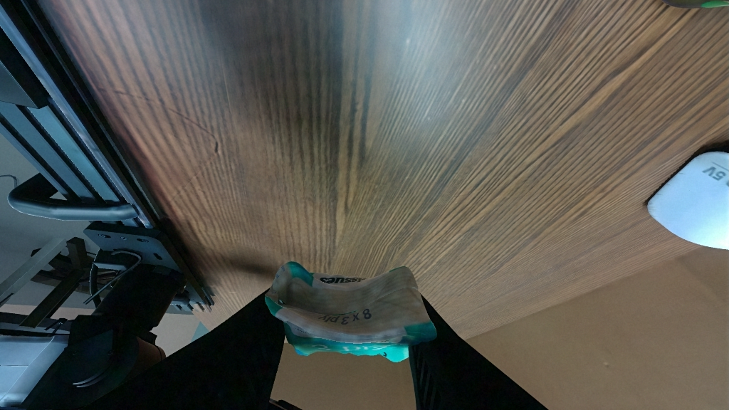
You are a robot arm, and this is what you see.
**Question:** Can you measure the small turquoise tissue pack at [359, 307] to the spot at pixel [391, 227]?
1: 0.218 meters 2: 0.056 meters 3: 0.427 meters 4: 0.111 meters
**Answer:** 1

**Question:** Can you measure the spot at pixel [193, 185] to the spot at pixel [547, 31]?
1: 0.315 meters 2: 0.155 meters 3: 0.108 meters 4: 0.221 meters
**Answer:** 1

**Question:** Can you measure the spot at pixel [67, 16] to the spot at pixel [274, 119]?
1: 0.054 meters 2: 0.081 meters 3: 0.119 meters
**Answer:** 3

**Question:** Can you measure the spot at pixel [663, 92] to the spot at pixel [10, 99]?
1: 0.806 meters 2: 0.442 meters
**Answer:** 2

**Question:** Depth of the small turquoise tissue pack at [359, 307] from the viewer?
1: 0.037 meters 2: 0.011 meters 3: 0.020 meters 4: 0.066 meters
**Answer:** 4

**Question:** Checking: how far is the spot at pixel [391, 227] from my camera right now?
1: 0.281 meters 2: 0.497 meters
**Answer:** 1

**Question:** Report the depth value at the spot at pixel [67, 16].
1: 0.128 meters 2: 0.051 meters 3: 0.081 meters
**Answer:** 1

